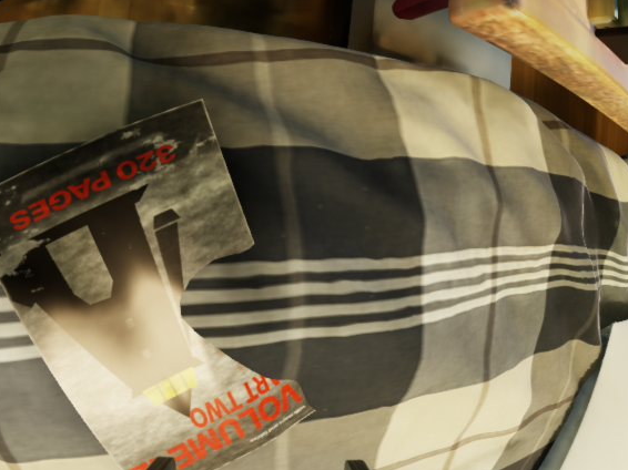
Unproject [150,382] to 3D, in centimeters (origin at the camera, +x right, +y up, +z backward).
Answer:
(-7.2, -6.5, -16.4)

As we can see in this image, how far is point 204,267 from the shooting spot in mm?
169

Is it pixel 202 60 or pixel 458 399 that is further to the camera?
pixel 458 399

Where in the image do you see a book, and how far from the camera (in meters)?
(101, 329), 0.150 meters

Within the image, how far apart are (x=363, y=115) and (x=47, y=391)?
0.22 m

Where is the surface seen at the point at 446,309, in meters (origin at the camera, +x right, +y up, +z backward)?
(0.079, -0.043, -0.234)

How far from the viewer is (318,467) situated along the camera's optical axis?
234mm

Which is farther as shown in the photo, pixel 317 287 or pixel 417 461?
pixel 417 461

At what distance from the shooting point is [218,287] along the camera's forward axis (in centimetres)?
17.1

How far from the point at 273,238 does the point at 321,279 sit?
0.03 metres

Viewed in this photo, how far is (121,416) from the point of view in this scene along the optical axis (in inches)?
6.21

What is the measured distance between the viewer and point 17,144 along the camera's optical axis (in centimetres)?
14.4

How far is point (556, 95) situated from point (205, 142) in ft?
4.68

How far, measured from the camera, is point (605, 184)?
0.34 metres

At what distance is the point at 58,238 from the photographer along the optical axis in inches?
5.39

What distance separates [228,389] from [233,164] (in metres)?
0.11

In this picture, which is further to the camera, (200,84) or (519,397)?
(519,397)

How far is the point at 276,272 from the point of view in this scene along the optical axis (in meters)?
0.18
